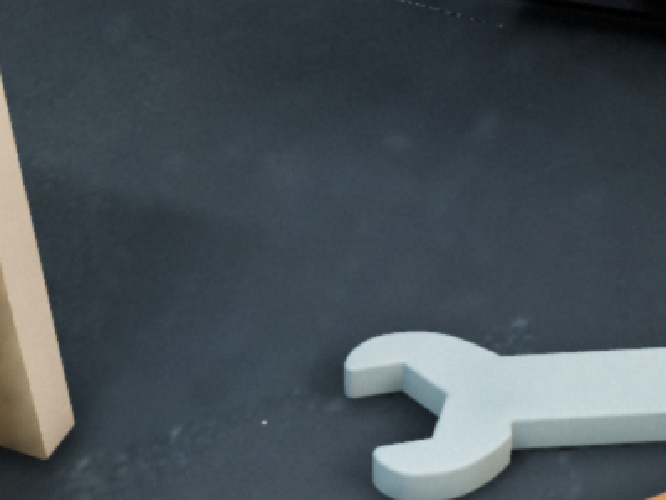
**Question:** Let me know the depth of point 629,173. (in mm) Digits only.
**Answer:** 364

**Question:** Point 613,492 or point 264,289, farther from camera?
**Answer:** point 264,289

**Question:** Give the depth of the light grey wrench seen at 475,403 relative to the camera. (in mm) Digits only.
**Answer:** 277

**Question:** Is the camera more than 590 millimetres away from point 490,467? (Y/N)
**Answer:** N.

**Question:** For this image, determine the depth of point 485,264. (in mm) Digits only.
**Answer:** 333

